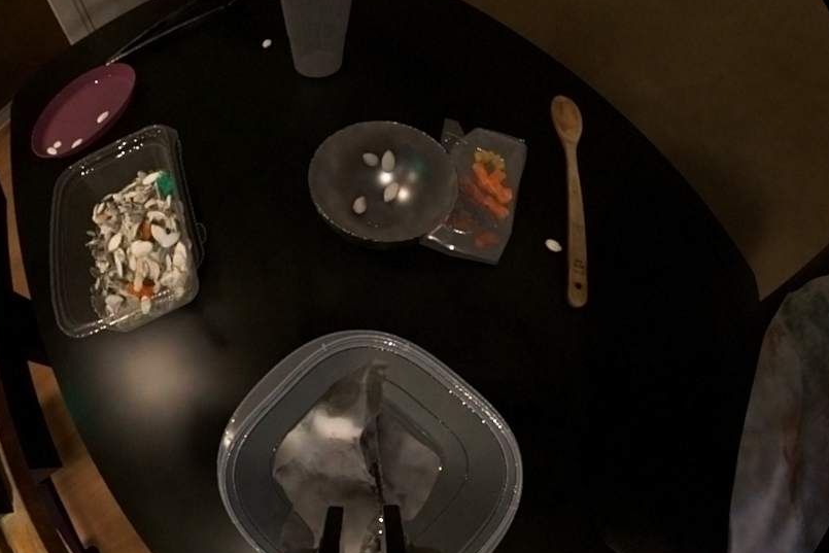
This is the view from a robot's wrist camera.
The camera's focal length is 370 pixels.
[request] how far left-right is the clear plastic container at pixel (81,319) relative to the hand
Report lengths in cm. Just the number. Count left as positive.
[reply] 23.2
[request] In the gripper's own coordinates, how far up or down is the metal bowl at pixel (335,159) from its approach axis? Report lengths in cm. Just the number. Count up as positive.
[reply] 21.7
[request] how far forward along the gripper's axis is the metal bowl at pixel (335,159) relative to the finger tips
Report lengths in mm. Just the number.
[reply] 178
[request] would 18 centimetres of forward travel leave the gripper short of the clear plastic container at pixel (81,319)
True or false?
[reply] False.
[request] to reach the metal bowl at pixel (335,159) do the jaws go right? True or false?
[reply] False.
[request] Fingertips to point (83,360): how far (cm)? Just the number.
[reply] 30.4
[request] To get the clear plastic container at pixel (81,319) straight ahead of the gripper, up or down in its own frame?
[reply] up
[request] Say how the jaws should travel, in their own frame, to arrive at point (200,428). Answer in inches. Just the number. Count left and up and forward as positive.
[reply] 5.3, -0.6, 5.3
